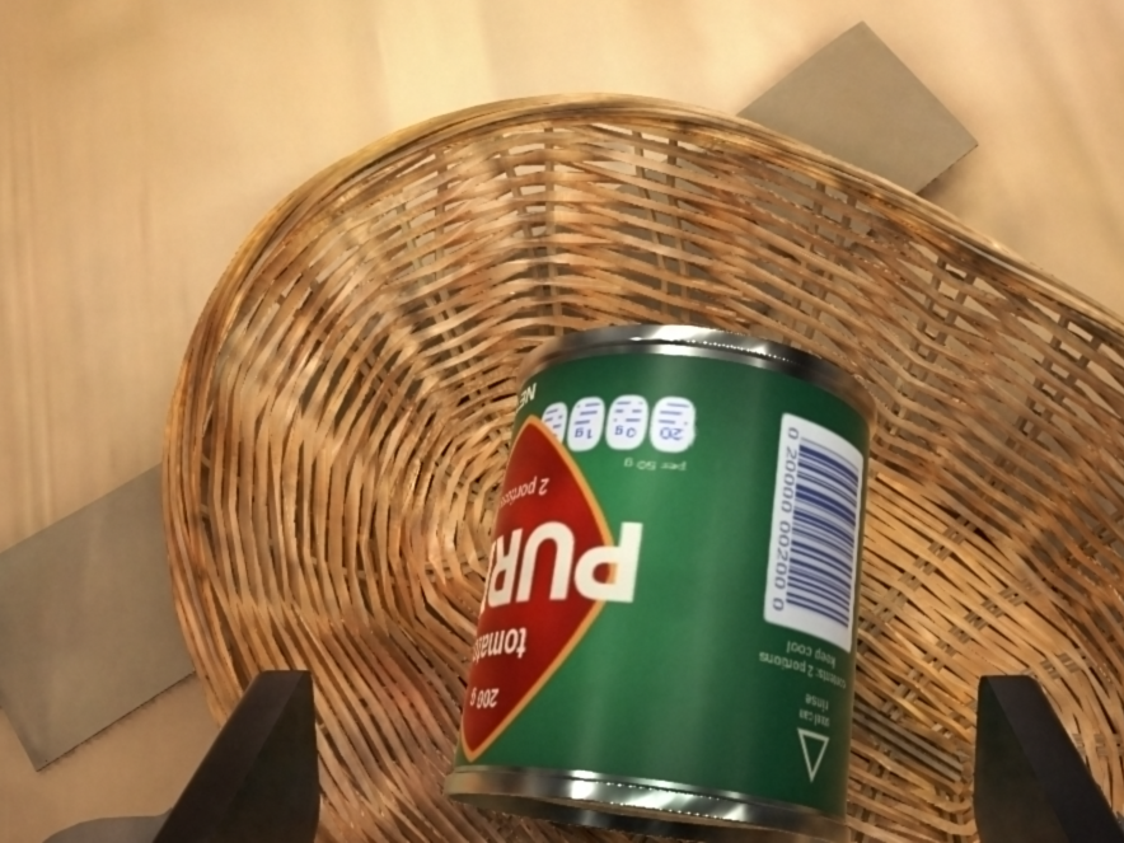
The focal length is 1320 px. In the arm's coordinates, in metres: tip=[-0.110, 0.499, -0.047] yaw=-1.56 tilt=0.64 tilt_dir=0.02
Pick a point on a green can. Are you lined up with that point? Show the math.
Green can: at (702, 469)
Spot straight below the gripper: (646, 724)
Error right in the picture ≈ 0.008 m
Error up in the picture ≈ 0.039 m
Picture right, in the arm's axes = (cos(yaw), sin(yaw)) = (cos(-1.56), sin(-1.56)) = (0.011, -1.000)
Picture up, in the arm's axes = (-sin(yaw), cos(yaw)) = (1.000, 0.011)
Move = error right × picture right + error up × picture up = 0.008 × (0.011, -1.000) + 0.039 × (1.000, 0.011) = (0.039, -0.008) m
Goal = tip + move = (-0.110, 0.499) + (0.039, -0.008) = (-0.071, 0.491) m
Distance to move = √(0.039² + (-0.008)²) = 0.040 m
Lined up (within 0.02 m)? 0.040 ≥ 0.02, so no
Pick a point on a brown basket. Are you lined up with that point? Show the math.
Brown basket: at (396, 729)
Spot straight below the gripper: (646, 724)
Error right in the picture ≈ -0.046 m
Error up in the picture ≈ 0.005 m
Picture right, in the arm's axes = (cos(yaw), sin(yaw)) = (cos(-1.56), sin(-1.56)) = (0.011, -1.000)
Picture up, in the arm's axes = (-sin(yaw), cos(yaw)) = (1.000, 0.011)
Move = error right × picture right + error up × picture up = -0.046 × (0.011, -1.000) + 0.005 × (1.000, 0.011) = (0.004, 0.046) m
Goal = tip + move = (-0.110, 0.499) + (0.004, 0.046) = (-0.106, 0.545) m
Distance to move = √(0.004² + 0.046²) = 0.046 m
Lined up (within 0.02 m)? 0.046 ≥ 0.02, so no
